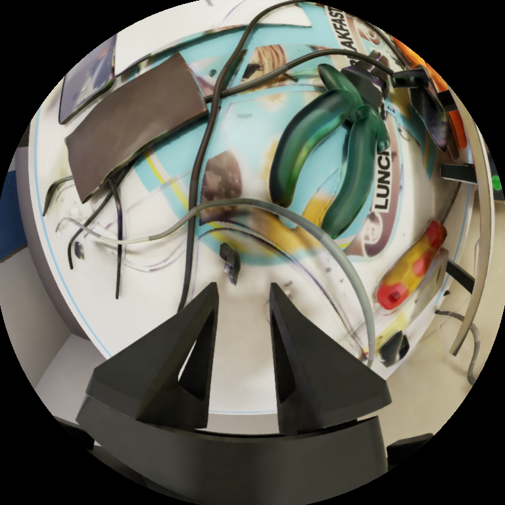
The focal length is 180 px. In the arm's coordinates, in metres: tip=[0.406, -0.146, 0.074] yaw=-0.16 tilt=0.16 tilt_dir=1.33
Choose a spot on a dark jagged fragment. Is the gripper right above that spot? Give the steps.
Dark jagged fragment: pixel (230, 261)
Where the gripper would land: (245, 263)
Error right in the picture ~ -0.009 m
Error up in the picture ~ 0.007 m
Picture right, in the arm's axes = (cos(yaw), sin(yaw)) = (cos(-0.16), sin(-0.16)) = (0.987, -0.159)
Picture up, in the arm's axes = (-sin(yaw), cos(yaw)) = (0.159, 0.987)
Move = error right * picture right + error up * picture up = -0.009 * (0.987, -0.159) + 0.007 * (0.159, 0.987) = (-0.008, 0.008) m
New position = tip + move = (0.406, -0.146) + (-0.008, 0.008) = (0.398, -0.138) m
Distance to move = sqrt((-0.008)**2 + 0.008**2) = 0.011 m
Lined up (within 0.02 m)? 0.011 < 0.02, so yes
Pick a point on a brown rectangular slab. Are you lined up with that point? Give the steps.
Brown rectangular slab: pixel (144, 105)
Where the gripper would land: (245, 263)
Error right in the picture ~ -0.063 m
Error up in the picture ~ 0.115 m
Picture right, in the arm's axes = (cos(yaw), sin(yaw)) = (cos(-0.16), sin(-0.16)) = (0.987, -0.159)
Picture up, in the arm's axes = (-sin(yaw), cos(yaw)) = (0.159, 0.987)
Move = error right * picture right + error up * picture up = -0.063 * (0.987, -0.159) + 0.115 * (0.159, 0.987) = (-0.044, 0.124) m
New position = tip + move = (0.406, -0.146) + (-0.044, 0.124) = (0.362, -0.022) m
Distance to move = sqrt((-0.044)**2 + 0.124**2) = 0.132 m
Lined up (within 0.02 m)? 0.132 >= 0.02, so no
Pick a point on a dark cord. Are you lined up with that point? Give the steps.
Dark cord: pixel (199, 155)
Where the gripper would land: (245, 263)
Error right in the picture ~ -0.026 m
Error up in the picture ~ 0.075 m
Picture right, in the arm's axes = (cos(yaw), sin(yaw)) = (cos(-0.16), sin(-0.16)) = (0.987, -0.159)
Picture up, in the arm's axes = (-sin(yaw), cos(yaw)) = (0.159, 0.987)
Move = error right * picture right + error up * picture up = -0.026 * (0.987, -0.159) + 0.075 * (0.159, 0.987) = (-0.014, 0.078) m
New position = tip + move = (0.406, -0.146) + (-0.014, 0.078) = (0.392, -0.068) m
Distance to move = sqrt((-0.014)**2 + 0.078**2) = 0.079 m
Lined up (within 0.02 m)? 0.079 >= 0.02, so no
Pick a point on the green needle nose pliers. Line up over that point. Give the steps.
Green needle nose pliers: pixel (344, 94)
Where the gripper would land: (245, 263)
Error right in the picture ~ 0.058 m
Error up in the picture ~ 0.117 m
Picture right, in the arm's axes = (cos(yaw), sin(yaw)) = (cos(-0.16), sin(-0.16)) = (0.987, -0.159)
Picture up, in the arm's axes = (-sin(yaw), cos(yaw)) = (0.159, 0.987)
Move = error right * picture right + error up * picture up = 0.058 * (0.987, -0.159) + 0.117 * (0.159, 0.987) = (0.076, 0.106) m
New position = tip + move = (0.406, -0.146) + (0.076, 0.106) = (0.482, -0.040) m
Distance to move = sqrt(0.076**2 + 0.106**2) = 0.130 m
Lined up already (within 0.02 m)? 0.130 >= 0.02, so no
